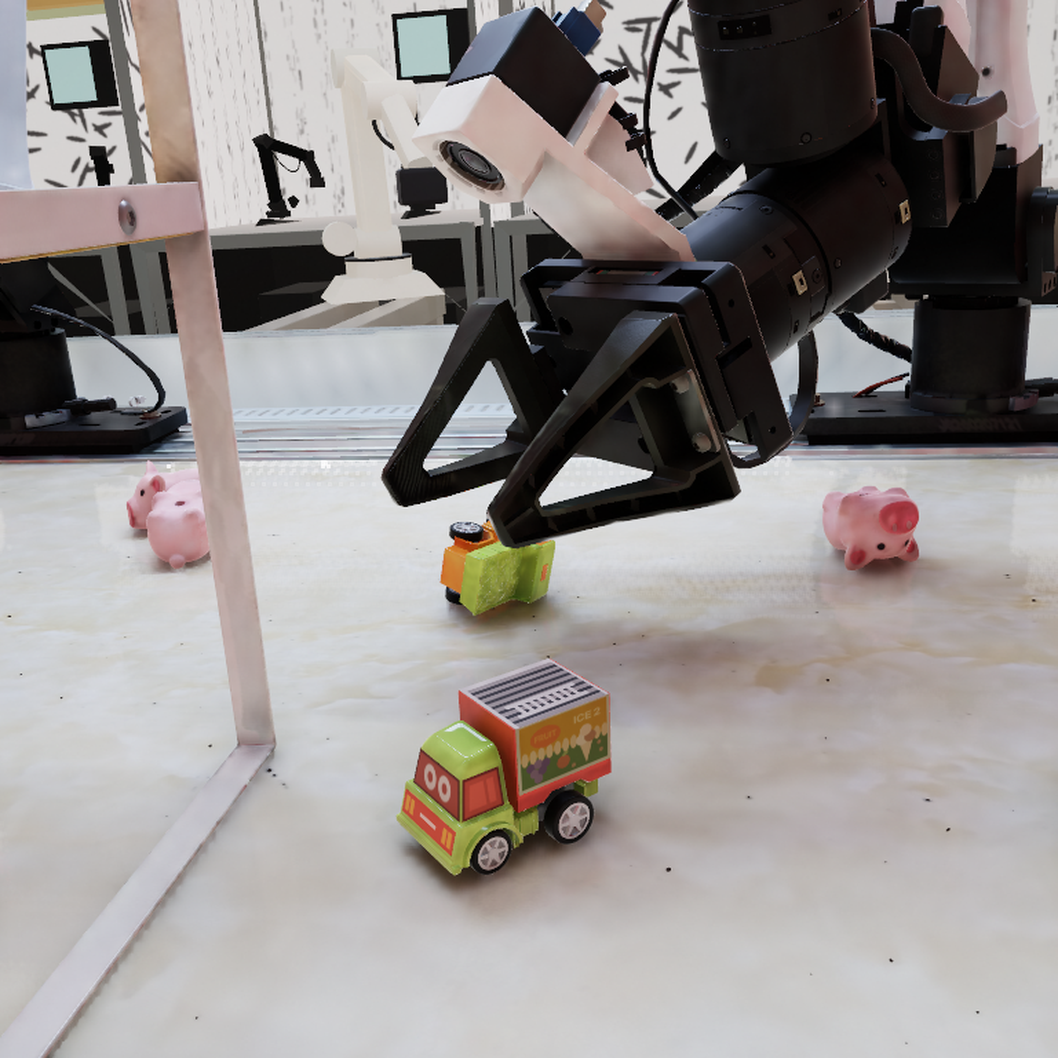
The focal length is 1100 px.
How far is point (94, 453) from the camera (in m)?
0.723
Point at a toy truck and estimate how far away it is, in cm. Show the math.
Position in the image: (496, 780)
Edge pixels: (454, 874), (572, 670)
Size in pixels = sqrt((572 - 454)^2 + (874 - 670)^2) = 236 px
Physical size ≈ 5.9 cm
Distance from the camera = focal length * physical size / size in pixels = 1100 * 5.9 / 236 = 27.5 cm
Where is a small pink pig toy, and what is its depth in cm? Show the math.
Position in the image: (861, 522)
Edge pixels: (825, 533), (918, 519)
Size in pixels = sqrt((918 - 825)^2 + (533 - 519)^2) = 94 px
Physical size ≈ 4.0 cm
Distance from the camera = focal length * physical size / size in pixels = 1100 * 4.0 / 94 = 46.8 cm
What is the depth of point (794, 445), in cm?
64.1
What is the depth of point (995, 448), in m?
0.614
